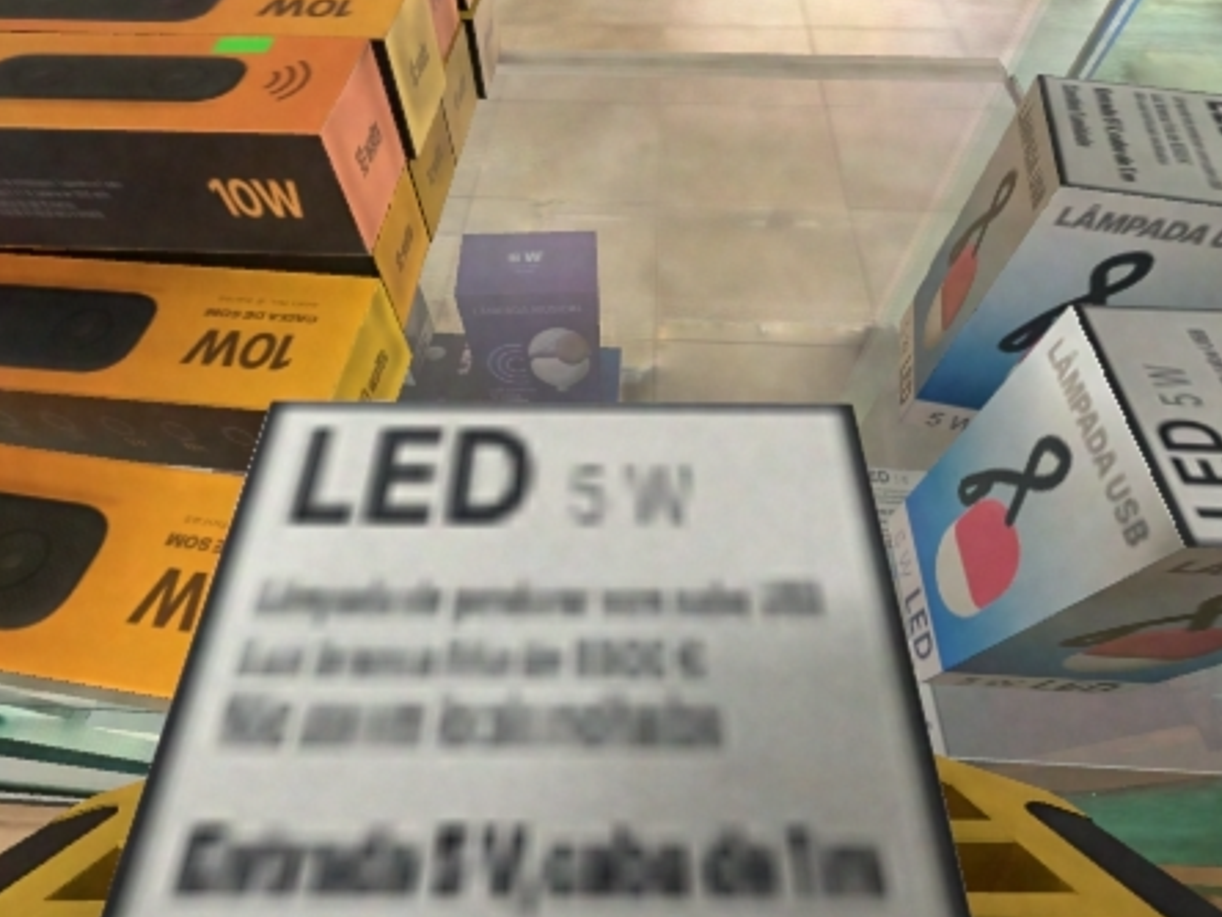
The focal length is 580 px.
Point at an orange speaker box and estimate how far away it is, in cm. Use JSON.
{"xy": [290, 125], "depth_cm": 18.4}
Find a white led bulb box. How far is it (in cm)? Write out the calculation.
Position in the image: (637, 810)
Edge pixels: (140, 791), (943, 791)
Apparent size = 943 - 140 = 803 px
Physical size ≈ 5.9 cm
Distance = focal length * physical size / apparent size = 580 * 5.9 / 803 = 4.3 cm
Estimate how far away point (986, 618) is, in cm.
14.8
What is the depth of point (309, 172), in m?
0.19
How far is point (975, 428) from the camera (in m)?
0.16
